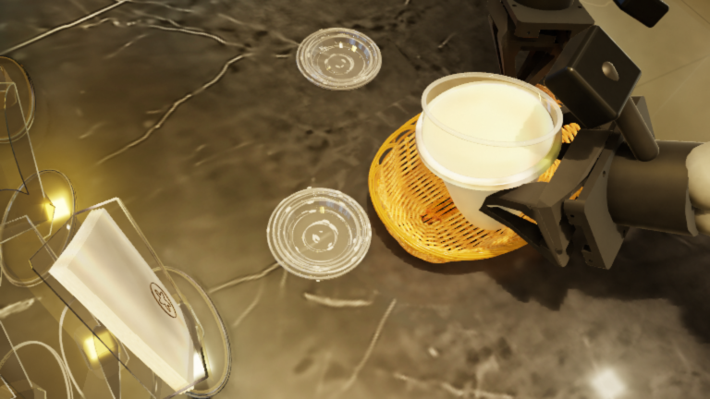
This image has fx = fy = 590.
Query: Work out how far the clear dish at pixel column 332, row 246 is from the camera's viewpoint. Round it. Answer in a sentence.
Result: Its depth is about 52 cm.
Query: Which has the larger depth value, the napkin holder at pixel column 184, row 292 or the spot at column 466, row 18? Answer in a sentence.
Result: I'd go with the spot at column 466, row 18.
Query: Between the white napkins at pixel column 91, row 262 and the spot at column 459, row 26, how much farther out is the latter? Round it. Tell me briefly.
Result: 32 cm, approximately.
Query: What distance is the orange woven basket at pixel column 383, row 206 from the camera at? Round it. Answer in a sentence.
Result: That's 51 cm.
Query: How far off is the spot at column 650, row 309 from whoever took this picture? Round it. Answer in a sentence.
Result: It's about 51 cm away.
Query: How far back from the lens is the spot at column 603, row 115? Round it. Answer in a sentence.
Result: I'd say 32 cm.
